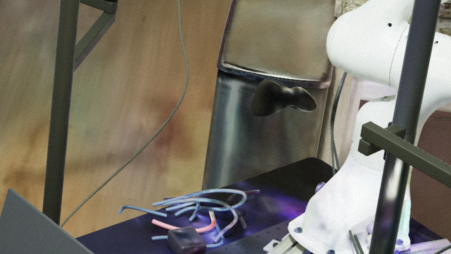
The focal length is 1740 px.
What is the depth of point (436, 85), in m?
2.834
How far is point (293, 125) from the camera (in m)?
3.884
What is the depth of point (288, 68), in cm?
386.5
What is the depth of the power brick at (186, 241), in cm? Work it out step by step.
Real size ~ 5.5 cm
Edge pixels: (173, 251), (198, 233)
Size in pixels = sqrt((198 - 173)**2 + (251 - 233)**2) = 31 px
Distance from the camera = focal length * real size / size in pixels = 1740 * 5.5 / 31 = 308.7 cm
